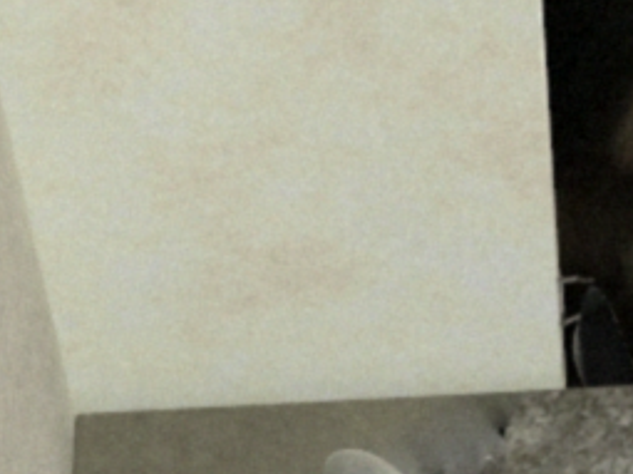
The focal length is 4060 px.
- Find the distance between the point at x=631, y=105 and the camera. (Unit: feet)
= 12.9
- More than 20 ft between the camera and the point at x=577, y=229? Yes or no?
= No
- Distance from camera to the point at x=567, y=299 minus distance to the point at x=631, y=378: what is it? (Unit: feet)
= 2.0
